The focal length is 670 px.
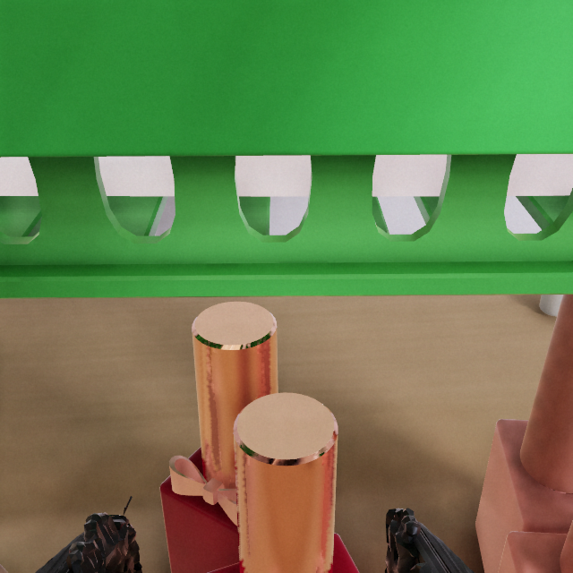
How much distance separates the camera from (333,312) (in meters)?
0.27

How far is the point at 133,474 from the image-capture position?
195mm

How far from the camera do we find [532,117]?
0.03 metres

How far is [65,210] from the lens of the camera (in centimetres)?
5.5

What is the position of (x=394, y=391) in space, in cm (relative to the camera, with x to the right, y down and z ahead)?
(3.7, 3.6, 22.8)

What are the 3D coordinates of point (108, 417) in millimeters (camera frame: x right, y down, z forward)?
(-57, 42, 217)

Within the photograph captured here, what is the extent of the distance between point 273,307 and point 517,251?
8.55 inches

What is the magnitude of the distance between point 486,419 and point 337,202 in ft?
0.59

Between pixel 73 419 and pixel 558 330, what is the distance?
0.15 metres

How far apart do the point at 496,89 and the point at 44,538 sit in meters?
0.18

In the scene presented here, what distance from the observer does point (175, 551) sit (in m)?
0.16

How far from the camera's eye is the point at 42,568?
74mm

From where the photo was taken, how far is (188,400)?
22.4cm

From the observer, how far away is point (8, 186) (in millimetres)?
69

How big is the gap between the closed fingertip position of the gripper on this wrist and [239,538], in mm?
20

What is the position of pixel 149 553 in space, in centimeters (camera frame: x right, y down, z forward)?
(-3.5, 6.9, 17.2)

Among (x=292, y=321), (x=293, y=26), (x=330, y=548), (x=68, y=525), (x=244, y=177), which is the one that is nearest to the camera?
(x=293, y=26)

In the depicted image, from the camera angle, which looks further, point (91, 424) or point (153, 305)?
point (153, 305)

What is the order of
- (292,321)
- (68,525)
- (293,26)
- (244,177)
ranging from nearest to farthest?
1. (293,26)
2. (244,177)
3. (68,525)
4. (292,321)

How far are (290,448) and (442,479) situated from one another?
4.33 inches

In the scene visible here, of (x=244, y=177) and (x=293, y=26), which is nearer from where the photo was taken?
(x=293, y=26)

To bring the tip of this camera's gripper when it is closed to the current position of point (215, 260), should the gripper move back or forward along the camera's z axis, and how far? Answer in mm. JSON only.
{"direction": "back", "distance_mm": 35}

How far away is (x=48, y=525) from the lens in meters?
0.18

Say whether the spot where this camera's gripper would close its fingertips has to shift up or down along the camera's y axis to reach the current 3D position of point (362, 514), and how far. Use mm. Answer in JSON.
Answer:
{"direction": "down", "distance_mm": 25}

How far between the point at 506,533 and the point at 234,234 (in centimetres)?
11.9

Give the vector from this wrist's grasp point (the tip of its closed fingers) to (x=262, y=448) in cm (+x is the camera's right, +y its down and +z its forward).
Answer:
(0.0, -1.3, 0.5)

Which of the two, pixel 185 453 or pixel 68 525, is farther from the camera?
pixel 185 453
